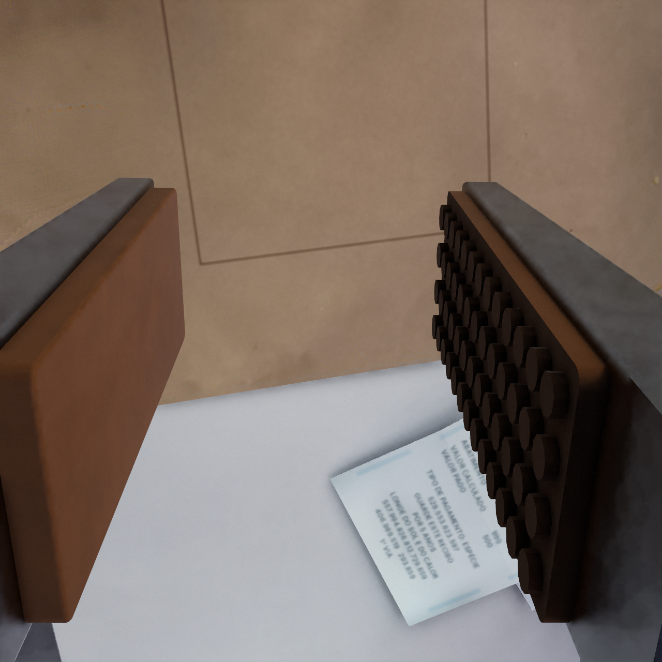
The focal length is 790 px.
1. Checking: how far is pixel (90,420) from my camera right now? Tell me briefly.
About 60 millimetres.
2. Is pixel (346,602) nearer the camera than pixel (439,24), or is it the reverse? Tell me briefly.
Going with pixel (439,24).
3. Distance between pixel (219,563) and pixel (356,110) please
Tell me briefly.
About 196 millimetres apart.
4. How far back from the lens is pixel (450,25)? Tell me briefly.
Its depth is about 290 millimetres.
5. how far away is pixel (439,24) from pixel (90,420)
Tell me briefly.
Roughly 265 millimetres in a straight line.
